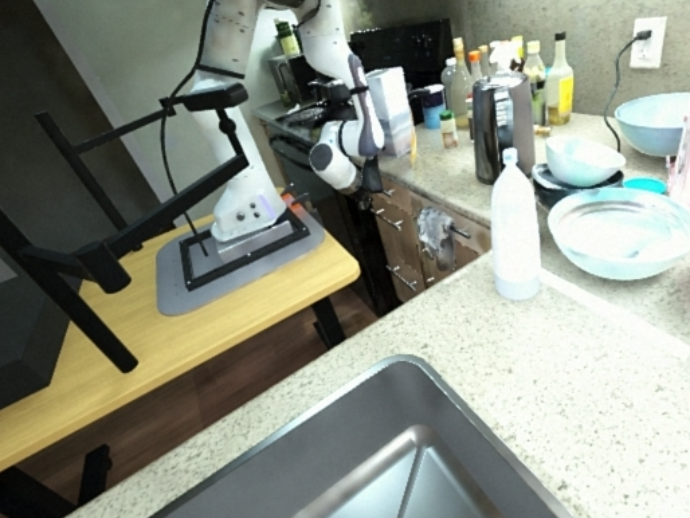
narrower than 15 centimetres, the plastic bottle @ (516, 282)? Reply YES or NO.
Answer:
YES
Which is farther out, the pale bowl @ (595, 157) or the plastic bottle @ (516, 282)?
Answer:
The pale bowl is deeper.
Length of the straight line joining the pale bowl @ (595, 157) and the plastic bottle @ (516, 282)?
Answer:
I'd say 38.6 centimetres.
